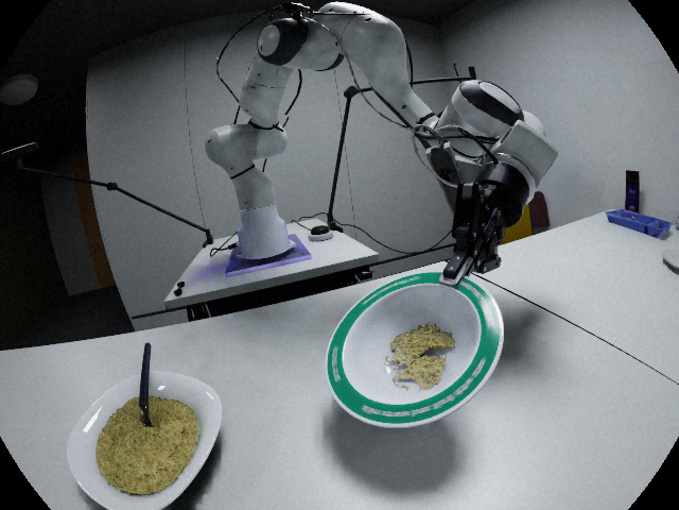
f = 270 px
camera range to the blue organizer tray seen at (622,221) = 68.1 cm
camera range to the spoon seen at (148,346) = 30.9 cm
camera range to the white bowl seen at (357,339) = 26.0 cm
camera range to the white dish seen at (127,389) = 25.2 cm
